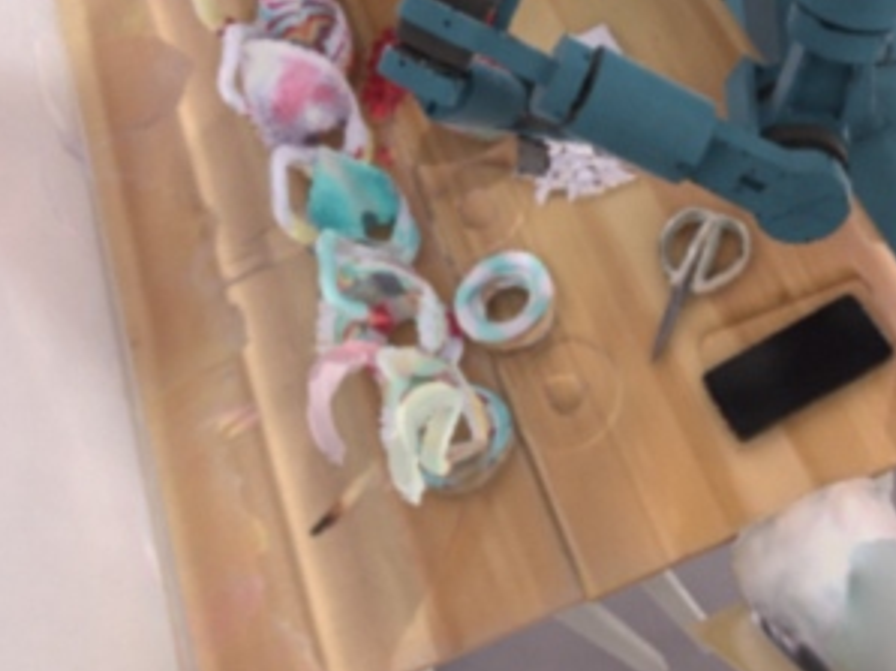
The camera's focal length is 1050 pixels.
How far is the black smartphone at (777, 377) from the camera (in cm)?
96.9
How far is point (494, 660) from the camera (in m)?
1.645
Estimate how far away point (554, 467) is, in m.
0.978
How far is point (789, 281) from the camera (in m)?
1.013
